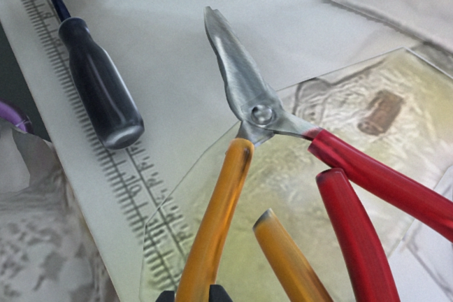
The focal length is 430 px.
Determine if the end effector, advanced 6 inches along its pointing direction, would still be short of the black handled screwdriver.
no
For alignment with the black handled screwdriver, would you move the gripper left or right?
left
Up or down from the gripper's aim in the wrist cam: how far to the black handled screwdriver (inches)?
up: 1.0 inches
